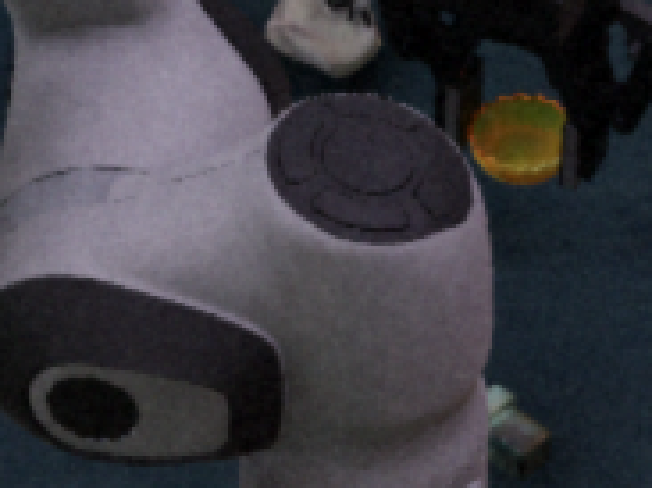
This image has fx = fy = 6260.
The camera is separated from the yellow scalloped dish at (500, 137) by 2.6 metres.
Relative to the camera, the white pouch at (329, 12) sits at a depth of 2.7 metres.
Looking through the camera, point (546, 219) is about 2.6 metres away.
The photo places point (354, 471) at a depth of 2.2 metres.
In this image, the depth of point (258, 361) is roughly 2.1 metres.
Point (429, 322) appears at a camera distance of 2.1 metres.
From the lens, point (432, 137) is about 2.1 metres away.
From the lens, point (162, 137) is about 2.2 metres away.
